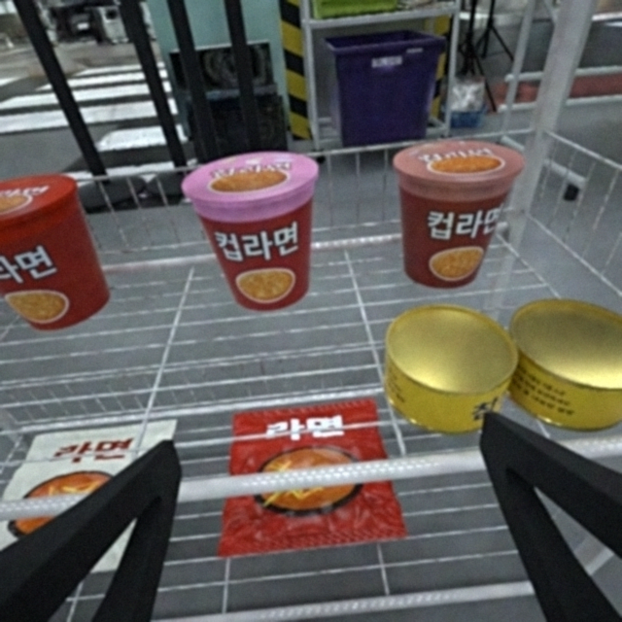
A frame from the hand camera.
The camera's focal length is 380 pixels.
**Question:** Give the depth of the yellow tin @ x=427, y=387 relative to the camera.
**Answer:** Approx. 0.205 meters.

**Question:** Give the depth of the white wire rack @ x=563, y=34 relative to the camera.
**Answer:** Approx. 0.294 meters.

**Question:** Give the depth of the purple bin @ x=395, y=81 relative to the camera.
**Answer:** Approx. 1.267 meters.

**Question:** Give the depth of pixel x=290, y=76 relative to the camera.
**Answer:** Approx. 1.659 meters.

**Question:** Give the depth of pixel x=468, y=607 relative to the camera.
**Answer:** Approx. 0.417 meters.

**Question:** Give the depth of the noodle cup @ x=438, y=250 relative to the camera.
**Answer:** Approx. 0.307 meters.

